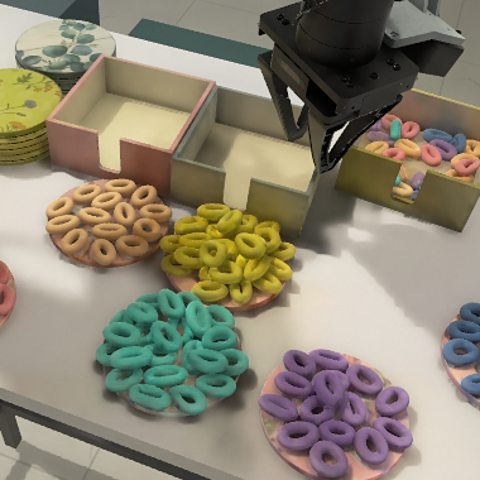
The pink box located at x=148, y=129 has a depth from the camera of 63.5 cm.
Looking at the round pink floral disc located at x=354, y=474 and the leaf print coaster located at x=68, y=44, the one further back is the leaf print coaster.
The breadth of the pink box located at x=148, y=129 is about 11.8 cm.
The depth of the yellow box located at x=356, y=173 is 58.4 cm.
